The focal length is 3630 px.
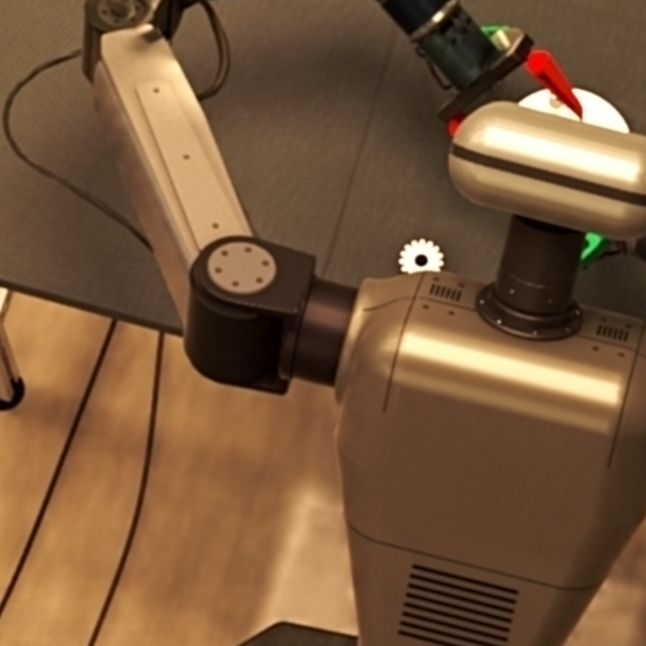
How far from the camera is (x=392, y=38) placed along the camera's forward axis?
368.9 centimetres

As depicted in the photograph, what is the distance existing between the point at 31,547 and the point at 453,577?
143.2 cm

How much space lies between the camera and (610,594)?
442.6 centimetres

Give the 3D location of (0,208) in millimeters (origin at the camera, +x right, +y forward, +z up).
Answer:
(-324, 3642, 115)

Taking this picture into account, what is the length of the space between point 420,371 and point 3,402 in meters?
1.568

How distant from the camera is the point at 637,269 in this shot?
360.8 centimetres

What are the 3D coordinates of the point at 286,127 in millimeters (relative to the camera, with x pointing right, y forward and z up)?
(-37, 3662, 198)

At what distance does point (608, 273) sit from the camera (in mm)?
3608

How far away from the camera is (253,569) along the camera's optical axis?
14.581 feet

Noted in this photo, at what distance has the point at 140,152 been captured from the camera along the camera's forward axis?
3.214 meters

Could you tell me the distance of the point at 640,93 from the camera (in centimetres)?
366.5

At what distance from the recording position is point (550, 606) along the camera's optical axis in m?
3.102

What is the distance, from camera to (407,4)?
3.447 meters

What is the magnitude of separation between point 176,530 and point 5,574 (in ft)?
0.710

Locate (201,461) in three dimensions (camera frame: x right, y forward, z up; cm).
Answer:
(-15.0, 448.8, -17.1)
